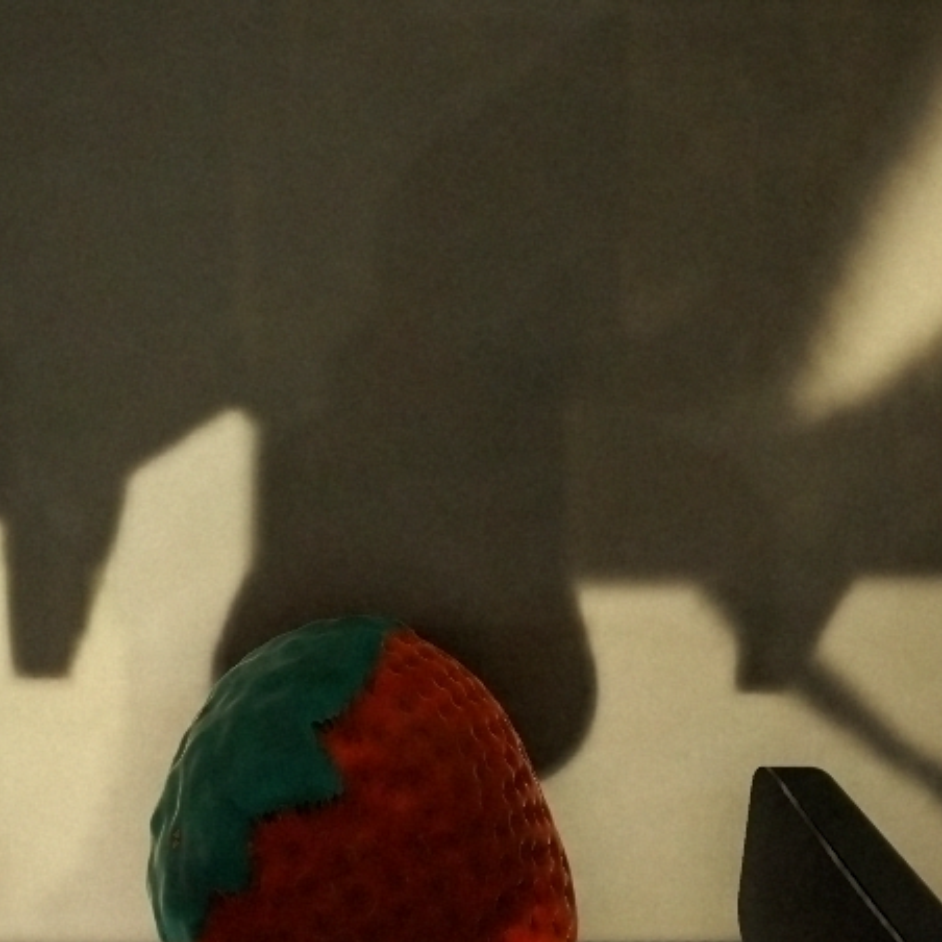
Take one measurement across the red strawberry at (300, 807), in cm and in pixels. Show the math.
Real span: about 4.1 cm
Edge pixels: (154, 807), (547, 807)
Span in the image = 547 - 154 = 393 px
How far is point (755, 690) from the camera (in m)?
0.123
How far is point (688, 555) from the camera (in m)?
0.119
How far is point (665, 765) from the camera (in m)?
0.125
